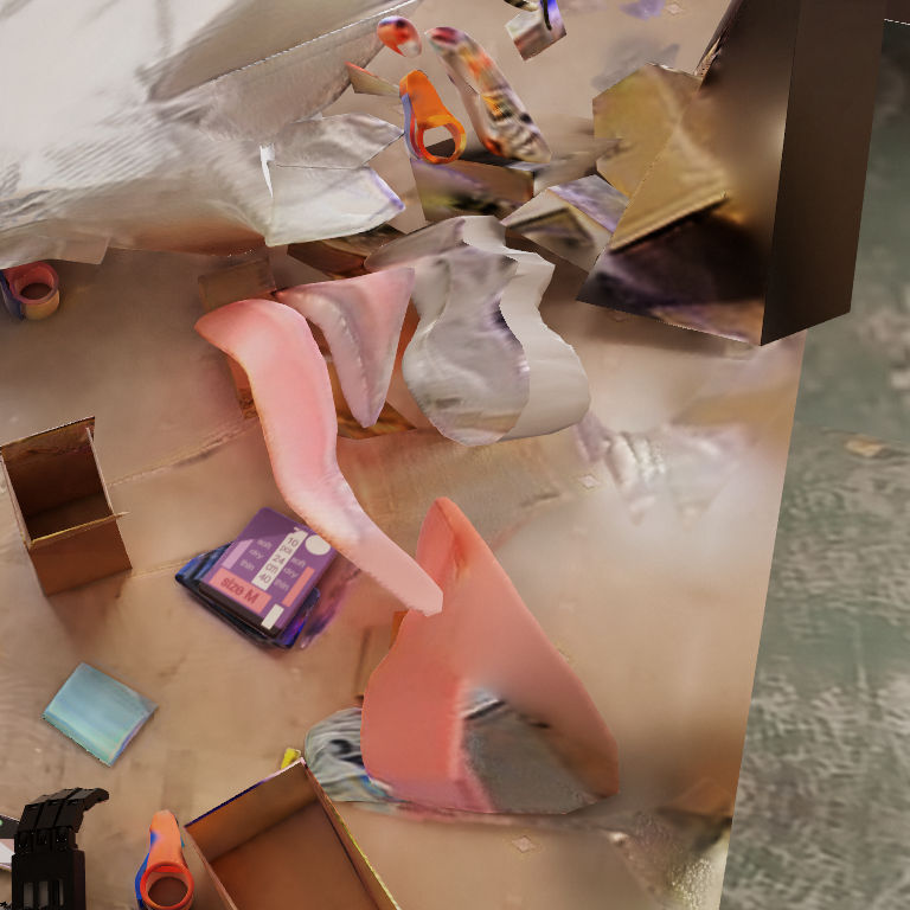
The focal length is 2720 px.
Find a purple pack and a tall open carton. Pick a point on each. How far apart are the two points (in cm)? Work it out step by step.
Purple pack: pixel (267, 598), depth ≈ 447.0 cm
Tall open carton: pixel (61, 511), depth ≈ 453.7 cm
Difference in the image plane ≈ 37.7 cm
Depth difference = 453.7 - 447.0 = 6.7 cm
Distance = sqrt(difference in the image plane^2 + depth difference^2) = sqrt(37.7^2 + 6.7^2) = 38.3 cm
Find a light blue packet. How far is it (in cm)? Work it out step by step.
Position in the image: (111, 719)
Opposite edges: (63, 684), (134, 736)
Span in the image = sqrt((134 - 63)^2 + (736 - 684)^2) = 88 px
Actual span ≈ 14.7 cm
Distance from the camera = focal length * actual span / span in the image = 2720 * 14.7 / 88 = 454.4 cm
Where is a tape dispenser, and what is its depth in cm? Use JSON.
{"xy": [168, 843], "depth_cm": 425.8}
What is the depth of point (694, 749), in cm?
444.1
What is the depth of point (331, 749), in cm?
437.7
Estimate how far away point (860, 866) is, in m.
5.147
